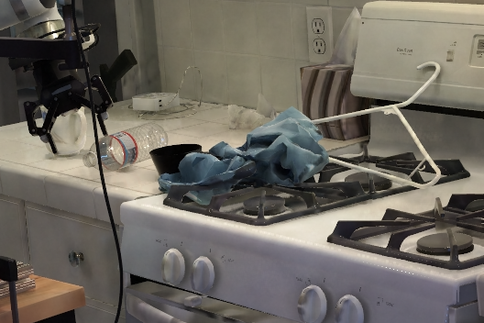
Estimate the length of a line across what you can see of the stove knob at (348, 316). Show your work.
Physical span ≈ 3.9 cm
Edges: (334, 316), (363, 316)
Span in the image = 363 − 334 = 29 px
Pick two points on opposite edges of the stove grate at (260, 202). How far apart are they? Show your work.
Physical span ≈ 31.6 cm
Edges: (173, 208), (372, 196)
Span in the image = √((372 − 173)² + (208 − 196)²) = 199 px
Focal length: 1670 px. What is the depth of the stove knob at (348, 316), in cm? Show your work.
Distance from the camera = focal length × physical span ÷ span in the image = 1670 × 3.9 ÷ 29 = 224.6 cm
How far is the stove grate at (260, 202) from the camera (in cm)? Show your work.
Distance from the camera = focal length × physical span ÷ span in the image = 1670 × 31.6 ÷ 199 = 265.2 cm
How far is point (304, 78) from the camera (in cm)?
311.1
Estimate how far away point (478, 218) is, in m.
2.446
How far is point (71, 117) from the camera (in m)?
3.113
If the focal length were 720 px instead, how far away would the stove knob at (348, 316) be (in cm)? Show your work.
Distance from the camera = focal length × physical span ÷ span in the image = 720 × 3.9 ÷ 29 = 96.8 cm
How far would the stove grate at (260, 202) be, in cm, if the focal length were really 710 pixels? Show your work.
Distance from the camera = focal length × physical span ÷ span in the image = 710 × 31.6 ÷ 199 = 112.7 cm
